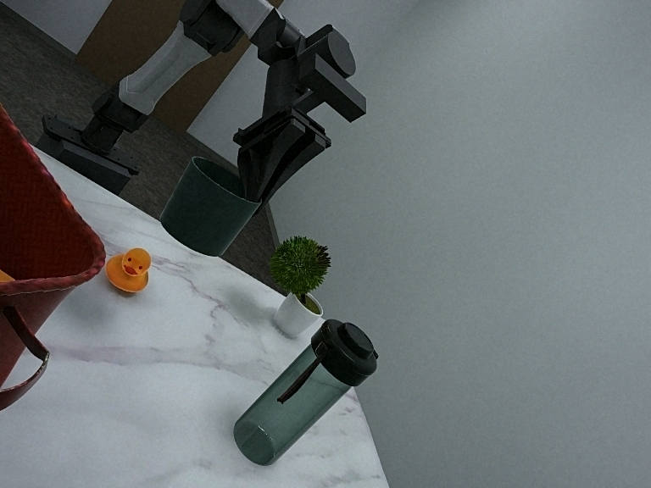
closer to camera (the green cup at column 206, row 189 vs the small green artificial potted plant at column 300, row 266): green cup
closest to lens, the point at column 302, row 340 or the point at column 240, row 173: point at column 240, row 173
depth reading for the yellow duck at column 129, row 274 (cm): 72
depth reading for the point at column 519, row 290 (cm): 185
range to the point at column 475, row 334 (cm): 190
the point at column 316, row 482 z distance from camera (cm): 72
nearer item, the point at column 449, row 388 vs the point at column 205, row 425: point at column 205, row 425
